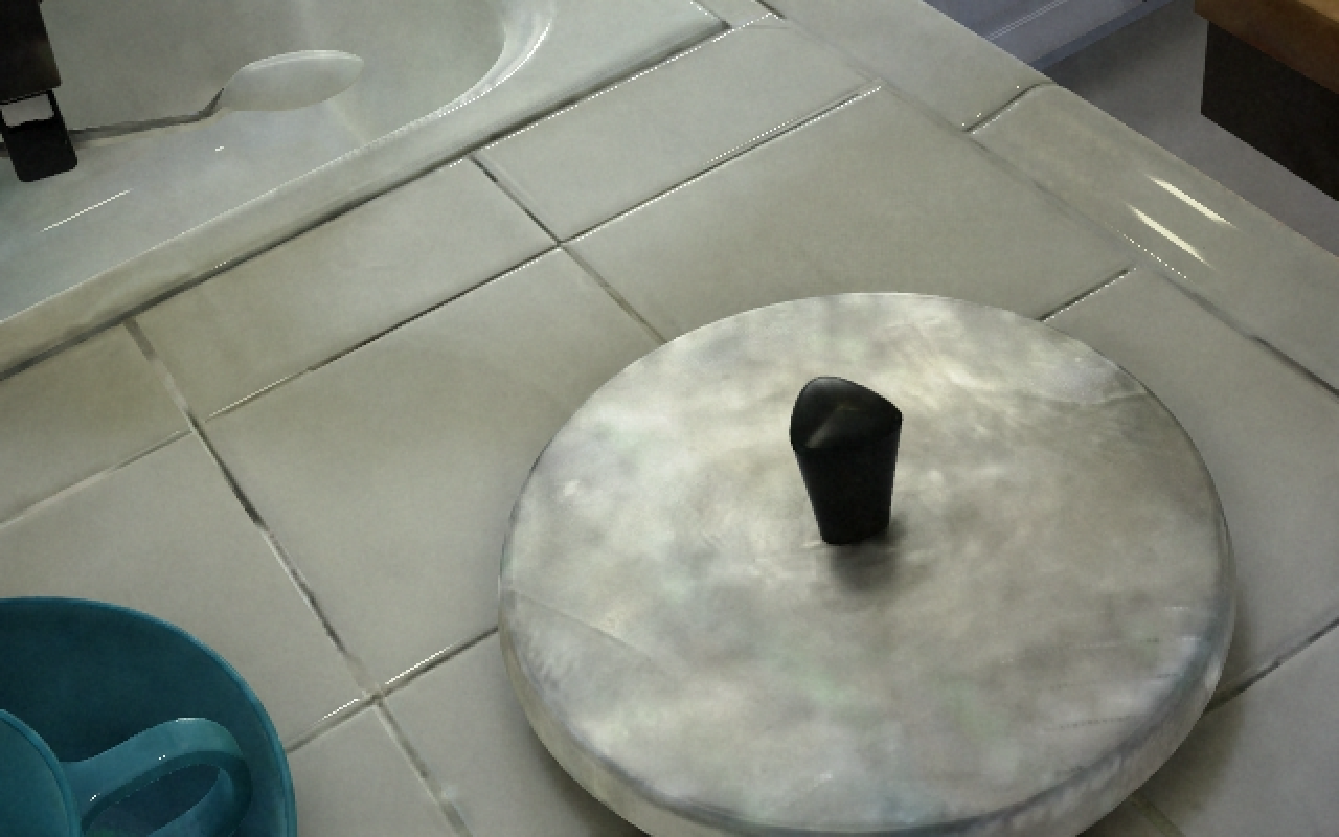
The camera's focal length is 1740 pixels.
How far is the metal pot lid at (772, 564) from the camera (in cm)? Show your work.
Real size ≈ 15.3 cm
Edge pixels: (500, 564), (1236, 564)
Size in pixels = 1236 - 500 = 736 px
Distance from the camera = focal length * real size / size in pixels = 1740 * 15.3 / 736 = 36.2 cm
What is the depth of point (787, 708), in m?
0.34
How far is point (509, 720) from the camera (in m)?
0.38
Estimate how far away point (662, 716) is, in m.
0.34
